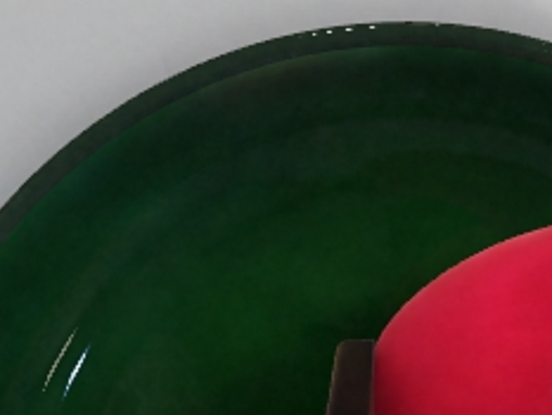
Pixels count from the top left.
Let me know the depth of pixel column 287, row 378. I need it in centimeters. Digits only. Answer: 27.3
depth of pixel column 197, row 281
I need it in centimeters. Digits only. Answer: 27.6
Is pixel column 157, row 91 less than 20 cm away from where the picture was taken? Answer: No
